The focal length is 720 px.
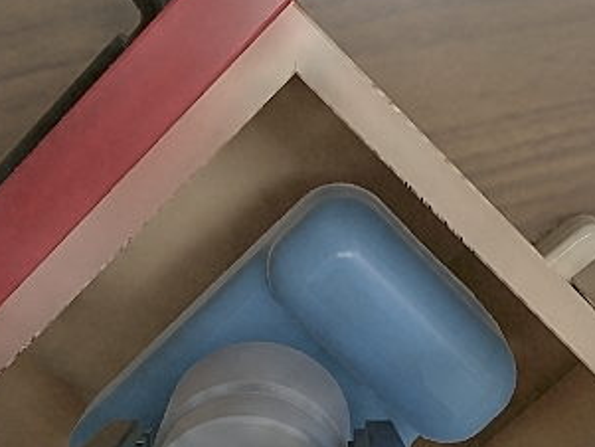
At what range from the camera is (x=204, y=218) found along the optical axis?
174 millimetres

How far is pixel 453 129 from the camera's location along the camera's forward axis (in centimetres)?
17.4

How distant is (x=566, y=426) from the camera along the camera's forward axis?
16.6 centimetres

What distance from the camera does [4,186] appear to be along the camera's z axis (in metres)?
0.09

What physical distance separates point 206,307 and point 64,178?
58 mm

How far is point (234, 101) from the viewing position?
8.1cm

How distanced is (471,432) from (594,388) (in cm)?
5.5

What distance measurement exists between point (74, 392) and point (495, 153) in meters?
0.12

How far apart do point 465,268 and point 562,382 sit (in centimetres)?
3.9

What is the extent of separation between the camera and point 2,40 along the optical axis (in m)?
0.16

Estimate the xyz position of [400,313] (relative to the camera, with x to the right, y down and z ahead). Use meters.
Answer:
(0.017, 0.015, 0.122)

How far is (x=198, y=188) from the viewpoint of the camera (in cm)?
17.2

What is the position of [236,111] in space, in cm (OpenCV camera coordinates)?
(-0.7, -1.3, 8.2)

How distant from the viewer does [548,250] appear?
0.18 m

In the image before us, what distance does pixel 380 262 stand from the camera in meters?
0.12

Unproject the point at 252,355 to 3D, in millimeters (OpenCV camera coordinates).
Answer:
(-8, 23, 130)
